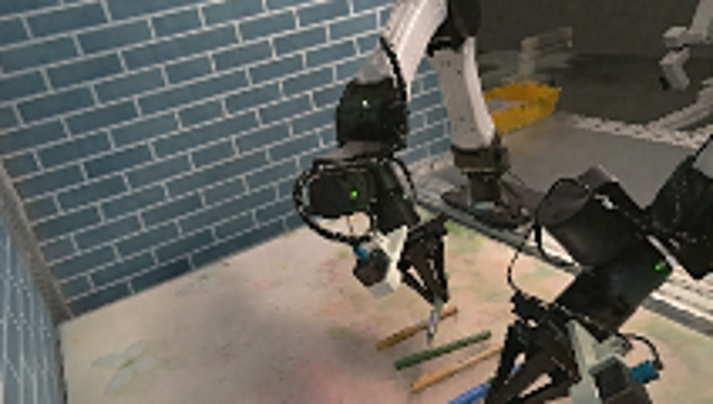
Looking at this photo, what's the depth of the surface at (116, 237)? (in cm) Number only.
100.9
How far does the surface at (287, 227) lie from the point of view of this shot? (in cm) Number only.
119.4
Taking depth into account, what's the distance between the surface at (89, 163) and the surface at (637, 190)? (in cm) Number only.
100.5
